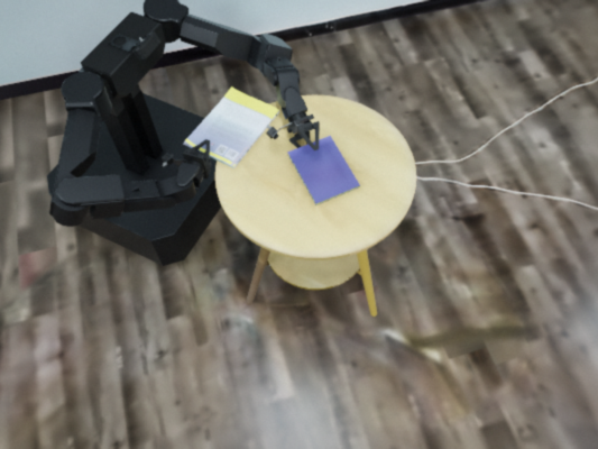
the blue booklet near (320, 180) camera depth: 1.70 metres
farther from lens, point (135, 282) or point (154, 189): point (135, 282)
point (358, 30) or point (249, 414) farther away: point (358, 30)
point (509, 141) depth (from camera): 2.70 metres
